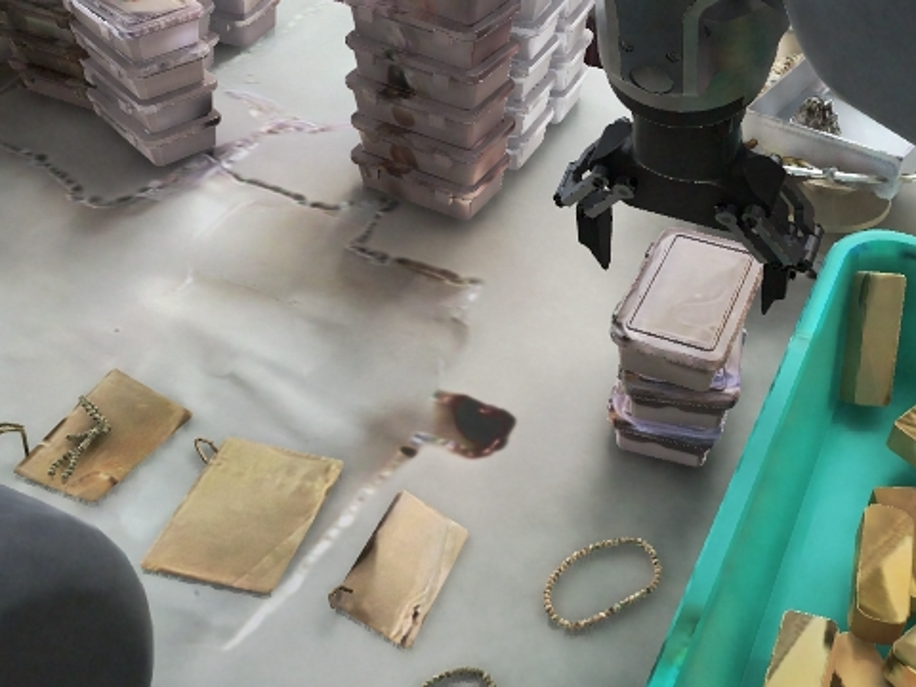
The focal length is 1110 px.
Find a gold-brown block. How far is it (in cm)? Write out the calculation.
Pixel: (873, 588)
Edges: (853, 572), (912, 577)
Apparent size = sqrt((912 - 853)**2 + (577 - 572)**2) = 59 px
Real size ~ 2.9 cm
Distance = focal length * real size / apparent size = 1110 * 2.9 / 59 = 54.6 cm
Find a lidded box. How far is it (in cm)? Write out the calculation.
Pixel: (422, 145)
Edges: (362, 146), (505, 150)
Apparent size = sqrt((505 - 362)**2 + (150 - 146)**2) = 143 px
Real size ~ 11.0 cm
Distance = focal length * real size / apparent size = 1110 * 11.0 / 143 = 85.4 cm
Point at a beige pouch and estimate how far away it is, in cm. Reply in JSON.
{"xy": [262, 495], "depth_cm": 64.3}
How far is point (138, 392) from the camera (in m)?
0.701
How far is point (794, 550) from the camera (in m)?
0.621
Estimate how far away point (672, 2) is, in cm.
36.3
